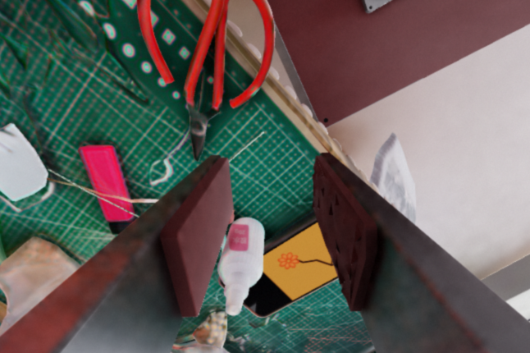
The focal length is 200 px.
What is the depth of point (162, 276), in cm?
3.4
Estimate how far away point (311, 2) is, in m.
0.48
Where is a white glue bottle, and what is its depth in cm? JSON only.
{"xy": [243, 246], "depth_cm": 15.3}
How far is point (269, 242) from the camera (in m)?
0.19
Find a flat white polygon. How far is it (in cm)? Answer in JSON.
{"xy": [13, 156], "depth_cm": 16.4}
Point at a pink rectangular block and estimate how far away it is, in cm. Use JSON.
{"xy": [102, 157], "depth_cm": 15.8}
